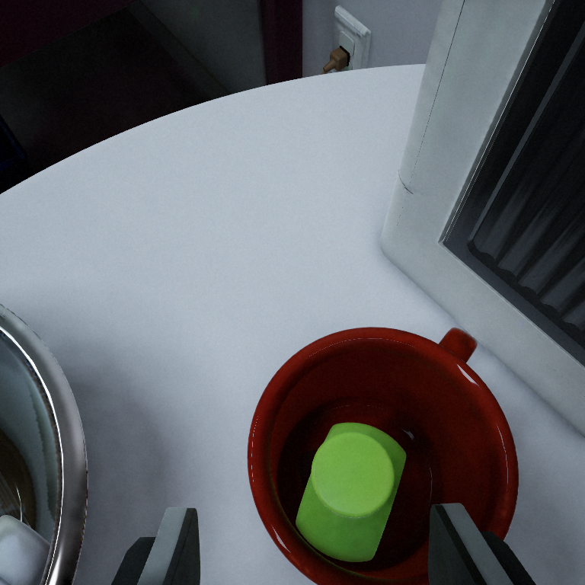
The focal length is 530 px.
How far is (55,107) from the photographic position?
1378mm

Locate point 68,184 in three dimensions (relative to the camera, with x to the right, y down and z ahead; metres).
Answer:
(-0.142, -0.068, 0.333)

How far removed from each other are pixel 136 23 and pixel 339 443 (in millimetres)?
1670

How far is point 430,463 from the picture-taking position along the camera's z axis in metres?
0.252

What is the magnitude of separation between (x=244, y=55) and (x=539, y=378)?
1.007m

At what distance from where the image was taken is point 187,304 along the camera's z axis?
295mm

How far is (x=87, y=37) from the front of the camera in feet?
4.910

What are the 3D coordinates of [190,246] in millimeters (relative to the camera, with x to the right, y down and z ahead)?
(-61, -27, 312)

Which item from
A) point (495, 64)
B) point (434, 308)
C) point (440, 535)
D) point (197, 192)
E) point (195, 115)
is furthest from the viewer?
point (195, 115)

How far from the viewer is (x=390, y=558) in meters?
0.234

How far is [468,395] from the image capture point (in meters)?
0.190

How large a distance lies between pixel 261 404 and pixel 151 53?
1.508 meters

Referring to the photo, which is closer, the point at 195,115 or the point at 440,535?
the point at 440,535

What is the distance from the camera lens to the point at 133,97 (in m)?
1.390

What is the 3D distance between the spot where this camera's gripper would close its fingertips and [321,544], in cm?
4.4

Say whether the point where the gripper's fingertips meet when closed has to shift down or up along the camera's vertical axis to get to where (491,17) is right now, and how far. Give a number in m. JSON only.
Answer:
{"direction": "up", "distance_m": 0.140}

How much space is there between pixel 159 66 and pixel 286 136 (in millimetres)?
1260

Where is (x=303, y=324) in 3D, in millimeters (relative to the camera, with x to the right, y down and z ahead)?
(6, 17, 289)

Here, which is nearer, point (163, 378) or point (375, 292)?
point (163, 378)

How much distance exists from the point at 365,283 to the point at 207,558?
0.528 feet

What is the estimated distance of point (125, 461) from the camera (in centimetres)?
25.7

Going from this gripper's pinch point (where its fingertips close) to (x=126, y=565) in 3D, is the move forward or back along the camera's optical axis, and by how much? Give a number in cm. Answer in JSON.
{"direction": "back", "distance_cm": 2.2}

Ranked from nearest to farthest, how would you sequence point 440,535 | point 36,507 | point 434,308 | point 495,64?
point 440,535, point 495,64, point 36,507, point 434,308

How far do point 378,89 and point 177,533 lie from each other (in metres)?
0.332

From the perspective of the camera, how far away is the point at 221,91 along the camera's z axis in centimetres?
128.6

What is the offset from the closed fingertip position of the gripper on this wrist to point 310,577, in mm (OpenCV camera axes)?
(0, 32, 36)

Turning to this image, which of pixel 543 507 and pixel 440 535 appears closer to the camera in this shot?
pixel 440 535
